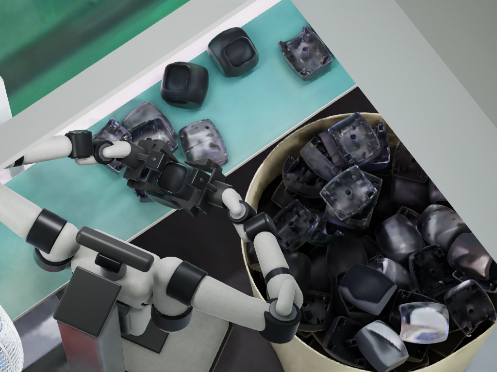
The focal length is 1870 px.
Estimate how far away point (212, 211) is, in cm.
542.4
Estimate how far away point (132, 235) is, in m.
4.682
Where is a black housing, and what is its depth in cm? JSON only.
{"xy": [338, 196], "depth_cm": 481.3}
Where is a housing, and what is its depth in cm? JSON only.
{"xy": [433, 321], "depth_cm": 469.4}
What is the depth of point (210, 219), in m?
5.418
